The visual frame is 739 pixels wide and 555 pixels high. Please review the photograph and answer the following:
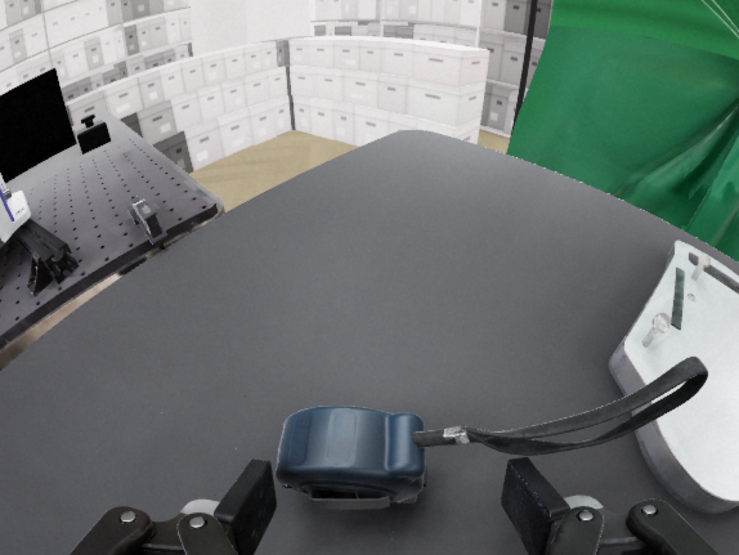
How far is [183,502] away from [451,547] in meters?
0.14

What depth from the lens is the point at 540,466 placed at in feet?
0.50

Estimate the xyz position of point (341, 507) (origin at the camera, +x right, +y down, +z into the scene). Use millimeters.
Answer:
(-12, 95, 122)

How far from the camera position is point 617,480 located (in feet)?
0.45

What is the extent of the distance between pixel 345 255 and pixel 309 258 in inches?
1.16

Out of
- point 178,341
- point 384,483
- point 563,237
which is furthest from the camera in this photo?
point 563,237

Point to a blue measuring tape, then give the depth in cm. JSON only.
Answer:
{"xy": [352, 466], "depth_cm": 10.4}

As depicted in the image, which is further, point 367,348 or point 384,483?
point 367,348

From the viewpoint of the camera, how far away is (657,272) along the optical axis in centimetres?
26.6

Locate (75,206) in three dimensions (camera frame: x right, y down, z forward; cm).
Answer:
(-42.4, -9.9, 36.9)

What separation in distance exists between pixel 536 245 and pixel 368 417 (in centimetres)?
24.7

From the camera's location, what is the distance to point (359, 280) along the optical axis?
0.859 ft

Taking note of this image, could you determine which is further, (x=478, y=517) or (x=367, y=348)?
(x=367, y=348)

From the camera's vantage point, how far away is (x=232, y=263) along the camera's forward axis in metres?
0.28

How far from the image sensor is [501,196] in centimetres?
36.0

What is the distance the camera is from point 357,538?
0.431 feet

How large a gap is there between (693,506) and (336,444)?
0.708ft

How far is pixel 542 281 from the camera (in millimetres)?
259
